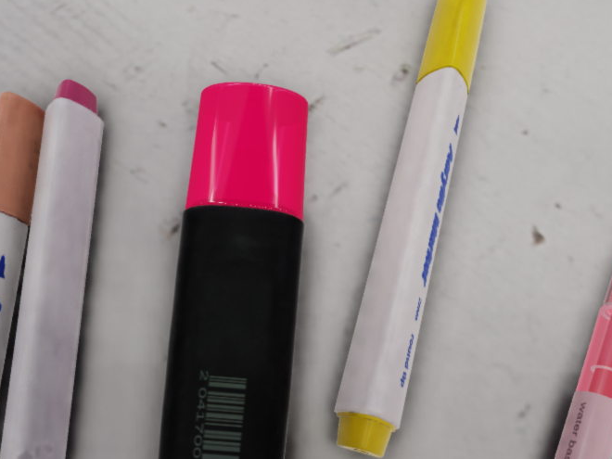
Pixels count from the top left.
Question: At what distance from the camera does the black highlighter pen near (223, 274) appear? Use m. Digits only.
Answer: 0.132

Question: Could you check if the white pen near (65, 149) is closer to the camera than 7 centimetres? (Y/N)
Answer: N.

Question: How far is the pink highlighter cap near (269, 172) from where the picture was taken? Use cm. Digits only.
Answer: 14.1

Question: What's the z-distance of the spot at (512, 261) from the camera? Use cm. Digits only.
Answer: 15.4

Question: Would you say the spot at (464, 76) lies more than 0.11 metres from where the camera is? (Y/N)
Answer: Y.

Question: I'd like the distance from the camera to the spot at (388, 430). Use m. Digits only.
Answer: 0.130

